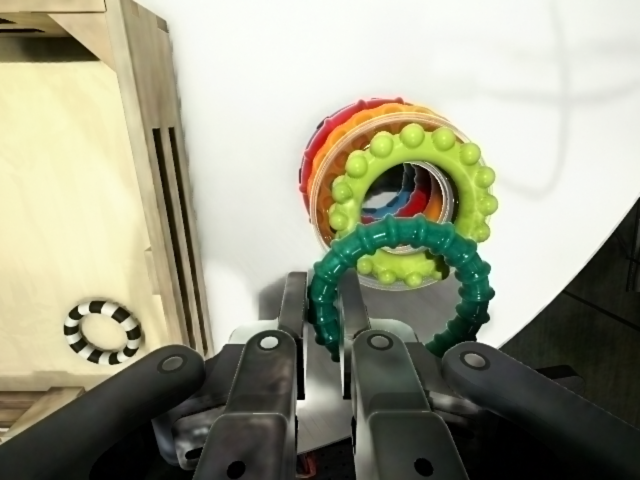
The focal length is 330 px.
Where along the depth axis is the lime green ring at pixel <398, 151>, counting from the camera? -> Roughly 4.9 inches.
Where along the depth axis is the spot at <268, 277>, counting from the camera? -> Roughly 10.6 inches.
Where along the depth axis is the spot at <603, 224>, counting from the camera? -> Roughly 9.9 inches.
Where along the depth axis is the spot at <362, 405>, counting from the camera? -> Roughly 2.4 inches.
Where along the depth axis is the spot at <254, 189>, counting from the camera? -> Roughly 9.6 inches.
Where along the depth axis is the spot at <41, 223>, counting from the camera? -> Roughly 9.8 inches.
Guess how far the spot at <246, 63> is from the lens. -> Roughly 8.5 inches.
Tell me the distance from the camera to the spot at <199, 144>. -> Roughly 9.2 inches.
